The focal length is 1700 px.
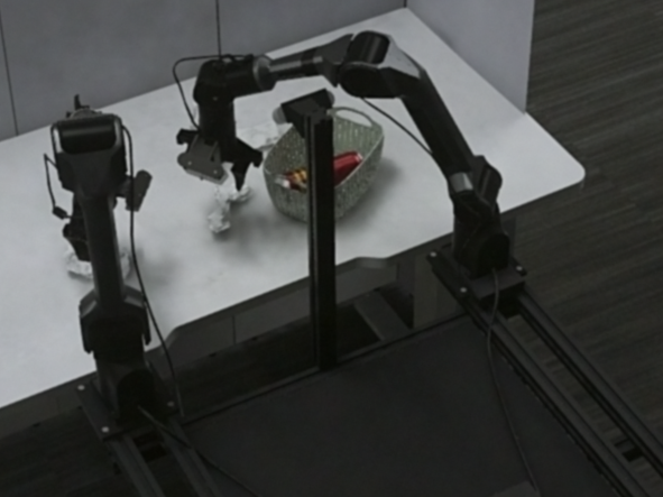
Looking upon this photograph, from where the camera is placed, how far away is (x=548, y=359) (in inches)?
143.04

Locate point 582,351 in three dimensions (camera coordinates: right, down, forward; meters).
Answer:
(0.384, 0.158, 2.594)

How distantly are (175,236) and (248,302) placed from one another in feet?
0.648

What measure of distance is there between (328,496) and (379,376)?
24.6cm

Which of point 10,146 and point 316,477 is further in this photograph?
point 10,146

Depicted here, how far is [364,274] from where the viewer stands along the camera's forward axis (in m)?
3.735

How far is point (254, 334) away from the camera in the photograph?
367.4 cm

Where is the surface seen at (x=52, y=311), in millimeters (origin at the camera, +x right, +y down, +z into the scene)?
(-444, 100, 2700)

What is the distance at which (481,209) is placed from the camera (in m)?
2.596

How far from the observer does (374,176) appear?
114.19 inches

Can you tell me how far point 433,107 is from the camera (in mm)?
2531

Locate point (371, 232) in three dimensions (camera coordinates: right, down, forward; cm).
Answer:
(6.7, -2.6, 282.7)

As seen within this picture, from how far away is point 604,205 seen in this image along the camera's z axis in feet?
13.115

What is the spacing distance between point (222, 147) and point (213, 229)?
17.6 centimetres

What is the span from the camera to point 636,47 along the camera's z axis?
4458mm

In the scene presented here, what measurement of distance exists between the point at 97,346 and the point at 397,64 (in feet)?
1.973

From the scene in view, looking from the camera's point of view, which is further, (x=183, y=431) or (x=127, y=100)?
(x=127, y=100)

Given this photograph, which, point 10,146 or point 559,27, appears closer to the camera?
point 10,146

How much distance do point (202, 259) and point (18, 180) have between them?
0.389 metres

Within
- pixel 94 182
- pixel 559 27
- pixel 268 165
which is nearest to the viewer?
pixel 94 182

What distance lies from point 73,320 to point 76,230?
0.520 feet

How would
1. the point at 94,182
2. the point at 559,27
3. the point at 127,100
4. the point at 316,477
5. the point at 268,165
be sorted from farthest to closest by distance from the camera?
the point at 559,27 > the point at 127,100 > the point at 268,165 > the point at 316,477 > the point at 94,182

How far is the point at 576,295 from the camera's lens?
3.776 m
